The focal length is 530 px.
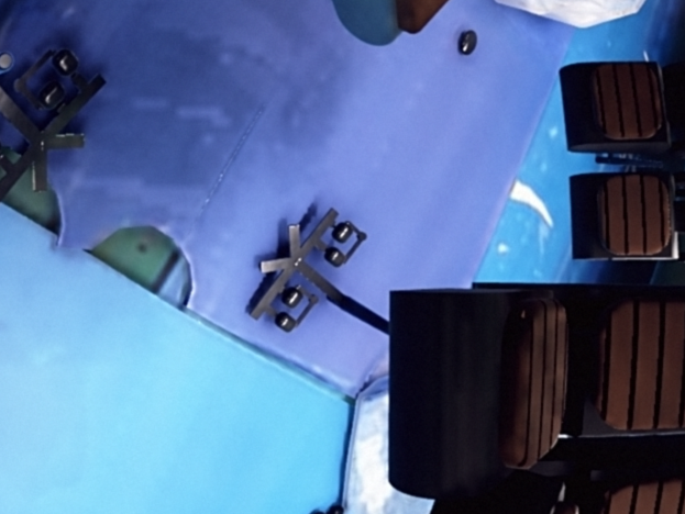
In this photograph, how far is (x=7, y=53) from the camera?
0.266 feet

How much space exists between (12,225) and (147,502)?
0.111 meters

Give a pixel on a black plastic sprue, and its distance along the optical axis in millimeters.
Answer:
(290, 294), 188 millimeters

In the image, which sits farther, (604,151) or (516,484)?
(604,151)

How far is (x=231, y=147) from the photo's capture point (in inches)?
6.82

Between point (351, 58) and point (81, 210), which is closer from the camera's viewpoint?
point (81, 210)

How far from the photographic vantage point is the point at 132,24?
0.467 feet

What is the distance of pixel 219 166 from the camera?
172mm

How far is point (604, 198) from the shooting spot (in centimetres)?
10.5

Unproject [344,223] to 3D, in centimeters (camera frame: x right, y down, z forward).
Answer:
(0.1, -1.2, 19.3)

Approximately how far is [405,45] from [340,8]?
0.449 ft

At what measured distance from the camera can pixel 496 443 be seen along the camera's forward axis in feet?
0.155

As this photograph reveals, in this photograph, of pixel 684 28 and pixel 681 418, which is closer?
pixel 681 418

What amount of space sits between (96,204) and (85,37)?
0.049 meters

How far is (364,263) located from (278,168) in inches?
2.30

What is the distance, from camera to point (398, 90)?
216 mm

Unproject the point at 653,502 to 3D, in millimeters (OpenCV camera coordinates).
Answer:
(41, 32, 57)

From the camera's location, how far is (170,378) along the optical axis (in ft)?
0.582
